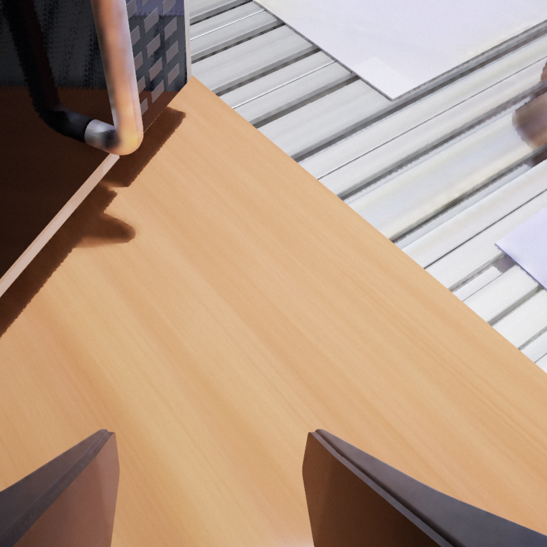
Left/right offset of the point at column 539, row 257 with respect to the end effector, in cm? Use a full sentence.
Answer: Laterally, the point at column 539, row 257 lies away from the gripper tips by 19.6 cm right.
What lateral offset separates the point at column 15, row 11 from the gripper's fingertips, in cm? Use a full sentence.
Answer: Measured sideways from the fingers, the position of the point at column 15, row 11 is 7.4 cm left.
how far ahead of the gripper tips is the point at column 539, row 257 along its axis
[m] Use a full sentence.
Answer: The approach depth from the fingertips to the point at column 539, row 257 is about 0.213 m.
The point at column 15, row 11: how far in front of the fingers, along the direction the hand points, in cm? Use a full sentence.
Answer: Ignoring sideways offset, the point at column 15, row 11 is ahead of the fingertips along the gripper's axis by 17.8 cm.
